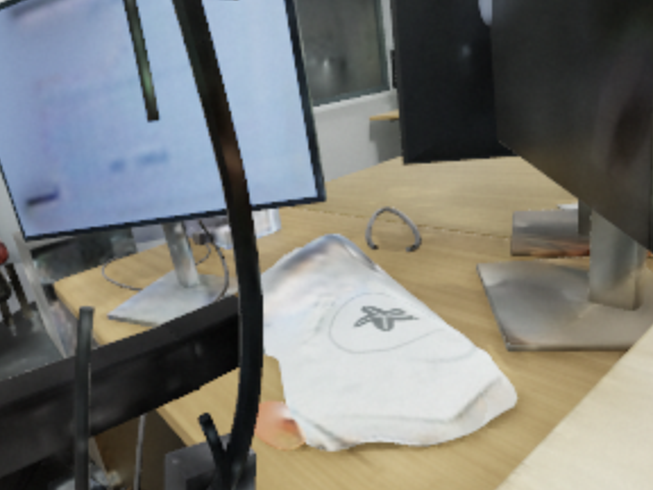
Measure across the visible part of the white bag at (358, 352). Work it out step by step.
Physical span ≈ 21.0 cm
Edges: (283, 390), (435, 314)
Apparent span = √((435 - 283)² + (390 - 314)²) = 170 px
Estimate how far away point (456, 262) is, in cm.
78.2
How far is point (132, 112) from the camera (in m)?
0.672
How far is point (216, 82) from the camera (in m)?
0.128
